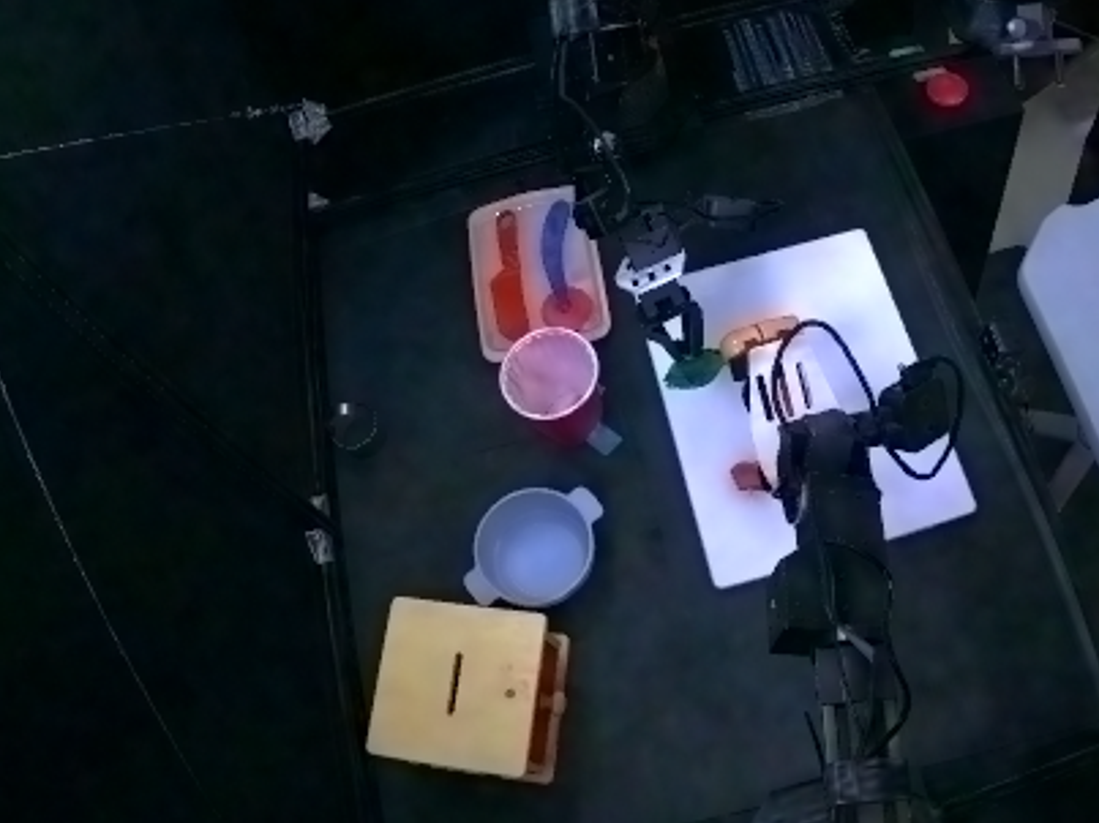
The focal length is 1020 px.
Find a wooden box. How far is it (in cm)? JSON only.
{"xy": [503, 707], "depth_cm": 82.5}
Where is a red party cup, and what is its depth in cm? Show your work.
Location: (549, 363)
Edges: (515, 344), (600, 416)
Apparent size = sqrt((600 - 515)**2 + (416 - 344)**2) = 111 px
Physical size ~ 11.4 cm
Depth = focal length * physical size / apparent size = 1020 * 11.4 / 111 = 104.8 cm
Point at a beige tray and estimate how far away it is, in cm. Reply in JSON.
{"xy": [576, 252], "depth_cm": 119.2}
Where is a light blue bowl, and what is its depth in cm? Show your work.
Location: (522, 560)
Edges: (474, 542), (593, 550)
Apparent size = sqrt((593 - 474)**2 + (550 - 542)**2) = 119 px
Physical size ~ 12.0 cm
Depth = focal length * physical size / apparent size = 1020 * 12.0 / 119 = 102.9 cm
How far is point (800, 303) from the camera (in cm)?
112.2
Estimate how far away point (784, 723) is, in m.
0.895
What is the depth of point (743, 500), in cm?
101.1
